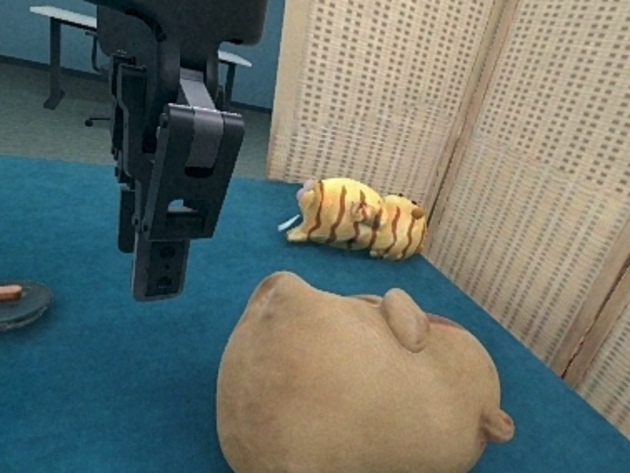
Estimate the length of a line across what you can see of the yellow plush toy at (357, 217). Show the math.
Actual size: about 21.1 cm
Opposite edges: (298, 206), (426, 231)
Apparent size = sqrt((426 - 298)^2 + (231 - 206)^2) = 130 px
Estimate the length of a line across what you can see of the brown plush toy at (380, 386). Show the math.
Actual size: about 20.0 cm
Opposite edges: (216, 386), (499, 386)
Apparent size = 499 - 216 = 283 px
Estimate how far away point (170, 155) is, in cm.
13.3
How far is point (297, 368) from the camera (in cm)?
21.7
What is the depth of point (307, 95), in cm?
83.0
